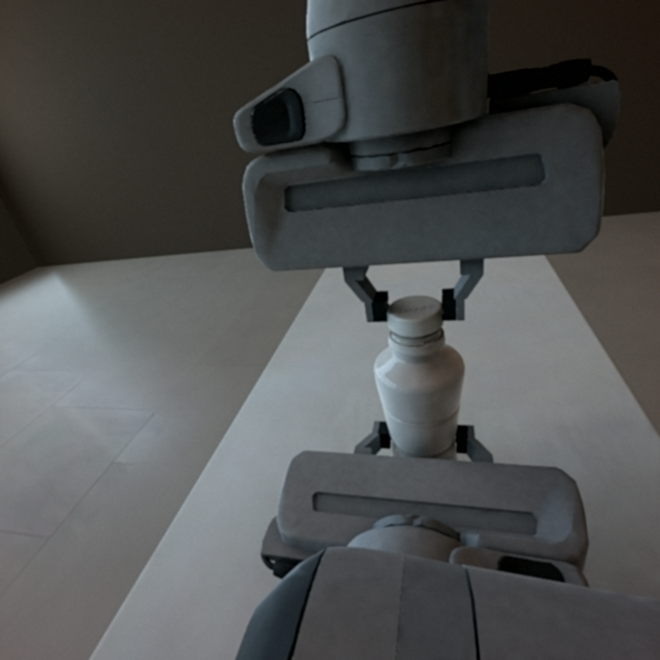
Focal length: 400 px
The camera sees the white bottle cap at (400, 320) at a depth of 26.5cm.
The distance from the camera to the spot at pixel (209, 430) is 155.4cm.
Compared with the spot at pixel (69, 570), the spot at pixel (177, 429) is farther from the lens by 46.1cm.
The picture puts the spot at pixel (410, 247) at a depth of 23.6cm.
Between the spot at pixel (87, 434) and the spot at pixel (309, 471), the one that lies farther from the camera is the spot at pixel (87, 434).
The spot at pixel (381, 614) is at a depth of 10.5cm.
